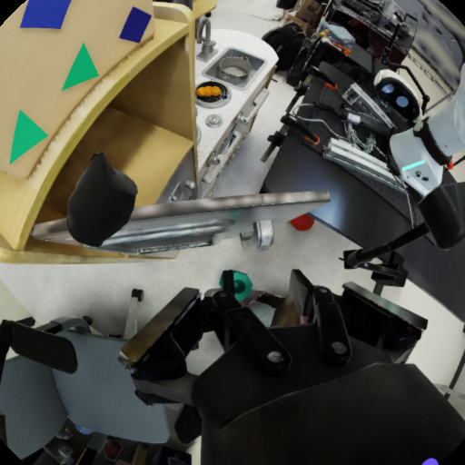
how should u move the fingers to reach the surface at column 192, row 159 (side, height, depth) Left by 101 mm / up by 134 mm / forward by 354 mm
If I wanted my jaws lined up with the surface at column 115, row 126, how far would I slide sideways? Left by 264 mm
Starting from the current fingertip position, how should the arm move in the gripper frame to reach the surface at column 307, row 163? Right by 171 mm / up by 130 mm / forward by 335 mm
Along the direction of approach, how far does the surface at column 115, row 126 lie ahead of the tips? Roughly 276 mm
